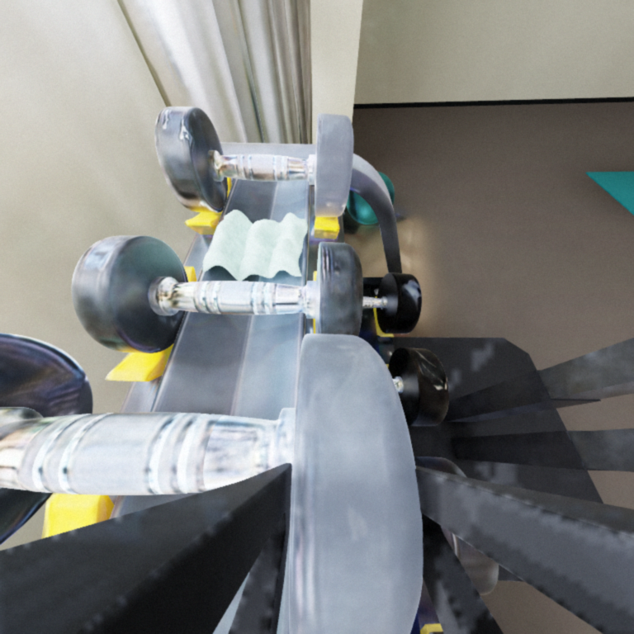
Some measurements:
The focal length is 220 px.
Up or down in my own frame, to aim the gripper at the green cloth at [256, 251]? up
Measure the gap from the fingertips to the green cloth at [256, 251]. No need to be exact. 0.26 m
